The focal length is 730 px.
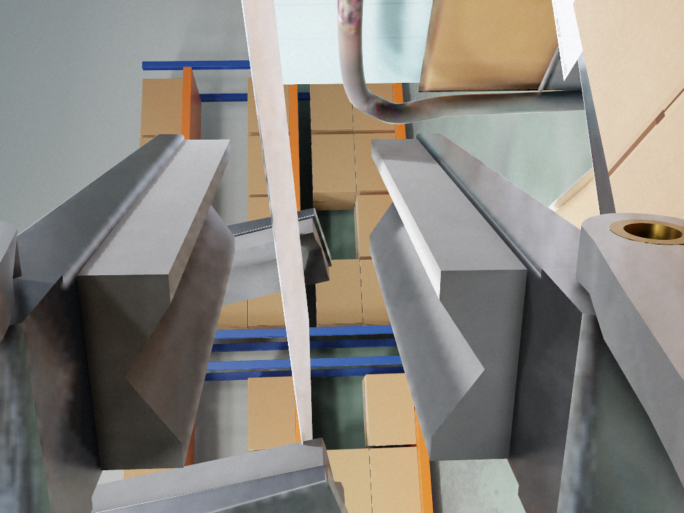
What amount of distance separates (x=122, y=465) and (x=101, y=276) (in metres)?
0.019

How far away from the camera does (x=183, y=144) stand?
0.114 m

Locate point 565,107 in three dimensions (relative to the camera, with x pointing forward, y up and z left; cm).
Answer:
(105.9, 21.7, -32.4)

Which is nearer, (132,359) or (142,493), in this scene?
(132,359)

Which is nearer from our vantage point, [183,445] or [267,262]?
[183,445]

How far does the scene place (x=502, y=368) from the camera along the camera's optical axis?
66mm

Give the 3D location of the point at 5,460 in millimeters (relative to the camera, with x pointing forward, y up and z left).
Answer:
(51, -14, 23)

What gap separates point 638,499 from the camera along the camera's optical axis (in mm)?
55

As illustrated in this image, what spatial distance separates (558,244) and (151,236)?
0.126ft

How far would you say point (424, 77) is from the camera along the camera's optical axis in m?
1.061

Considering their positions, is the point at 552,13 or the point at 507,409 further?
the point at 552,13

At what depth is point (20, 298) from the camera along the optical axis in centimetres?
5.2

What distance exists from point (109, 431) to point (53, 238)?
0.72 inches

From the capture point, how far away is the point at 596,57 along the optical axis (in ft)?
1.133

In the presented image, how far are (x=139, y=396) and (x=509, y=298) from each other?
0.034m

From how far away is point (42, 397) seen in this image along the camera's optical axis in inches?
2.05

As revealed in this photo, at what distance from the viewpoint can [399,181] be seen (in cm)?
9.2
